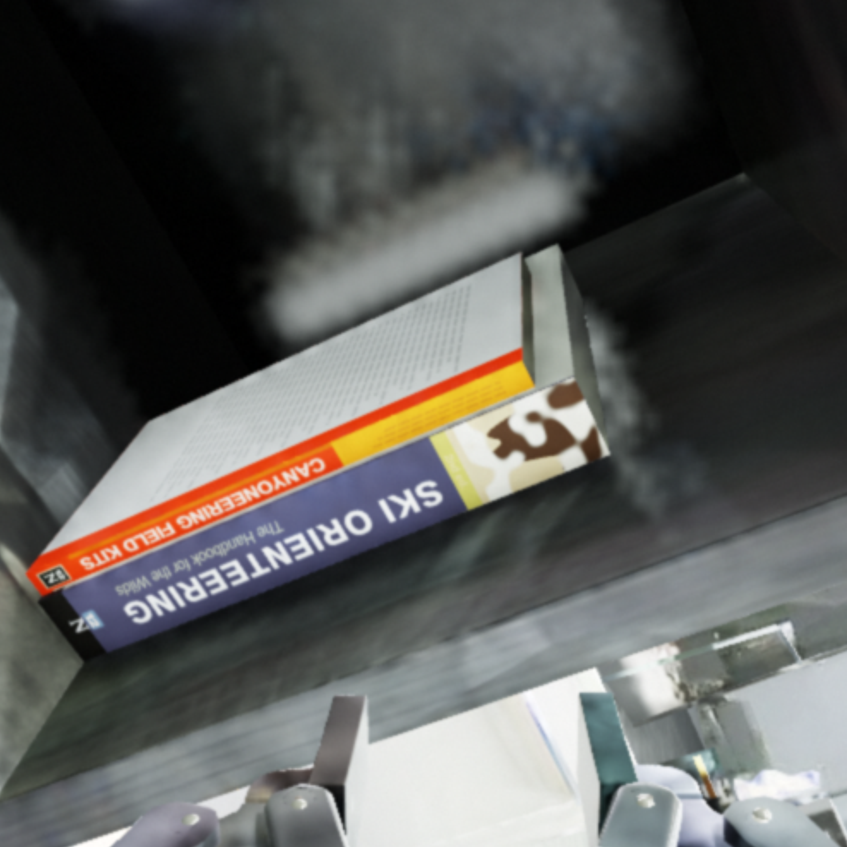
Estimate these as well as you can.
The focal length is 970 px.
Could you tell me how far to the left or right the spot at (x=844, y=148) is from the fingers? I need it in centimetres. Looks like 12.2 cm right.
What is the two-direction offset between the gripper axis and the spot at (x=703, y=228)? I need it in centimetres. To center the spot at (x=703, y=228) on the tool axis, the gripper moves 12.5 cm right and 10.7 cm up.
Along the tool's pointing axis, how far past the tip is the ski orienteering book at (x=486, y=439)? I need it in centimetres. Roughly 13.5 cm.
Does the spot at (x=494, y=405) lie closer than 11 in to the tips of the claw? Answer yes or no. yes
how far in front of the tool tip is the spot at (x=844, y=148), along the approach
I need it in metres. Estimated 0.133 m.
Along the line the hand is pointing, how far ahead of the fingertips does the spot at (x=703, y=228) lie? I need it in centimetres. 33.6 cm ahead.
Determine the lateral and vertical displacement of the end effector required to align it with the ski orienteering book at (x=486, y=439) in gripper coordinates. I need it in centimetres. The gripper should go 0.5 cm right and 3.5 cm up.
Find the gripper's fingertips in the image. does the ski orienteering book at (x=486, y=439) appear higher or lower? In the image, the ski orienteering book at (x=486, y=439) appears higher than the gripper's fingertips.
